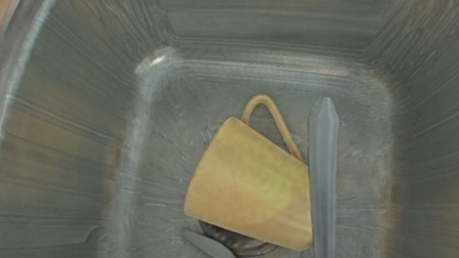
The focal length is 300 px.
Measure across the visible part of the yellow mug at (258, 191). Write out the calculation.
True size ≈ 11.8 cm
Opposite edges: (244, 234), (282, 119)
Size in pixels = √((282 − 244)² + (234 − 119)²) = 121 px
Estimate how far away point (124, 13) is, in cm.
27.9
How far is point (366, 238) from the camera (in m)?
0.307
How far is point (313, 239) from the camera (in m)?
0.130
